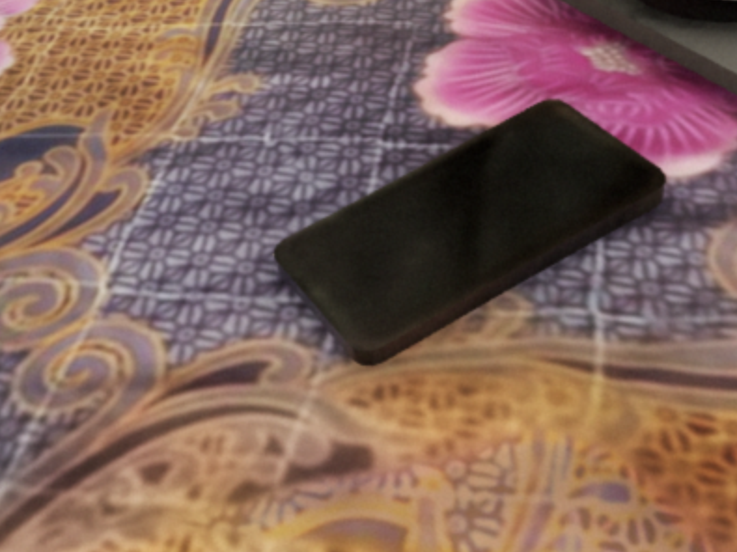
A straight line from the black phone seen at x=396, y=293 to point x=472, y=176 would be 3.2 in long.
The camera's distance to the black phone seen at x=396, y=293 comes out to 16.4 in.
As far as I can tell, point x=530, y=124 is 19.0 in from the camera.
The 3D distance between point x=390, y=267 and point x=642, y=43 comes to 8.3 in.
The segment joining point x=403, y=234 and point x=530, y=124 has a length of 3.8 in.
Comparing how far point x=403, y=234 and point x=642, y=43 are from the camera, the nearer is point x=403, y=234.
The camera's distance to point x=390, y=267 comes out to 16.8 in.
